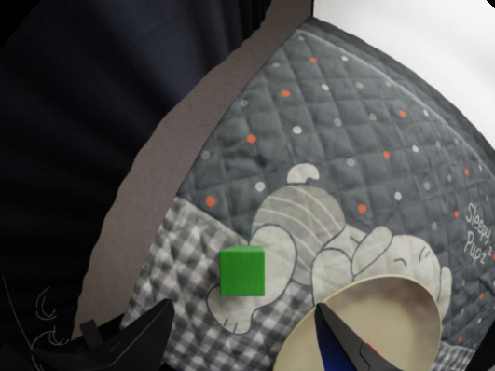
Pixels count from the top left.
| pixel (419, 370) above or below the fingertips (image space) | below |
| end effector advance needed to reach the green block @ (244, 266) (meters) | 0.026 |
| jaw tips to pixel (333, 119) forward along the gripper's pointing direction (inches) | 5.7 |
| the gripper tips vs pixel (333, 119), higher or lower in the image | lower |
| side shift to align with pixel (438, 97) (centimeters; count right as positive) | 27.3 |
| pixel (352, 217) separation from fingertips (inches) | 5.6 |
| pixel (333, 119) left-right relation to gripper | right |
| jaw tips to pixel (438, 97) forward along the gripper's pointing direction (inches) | 7.1 |
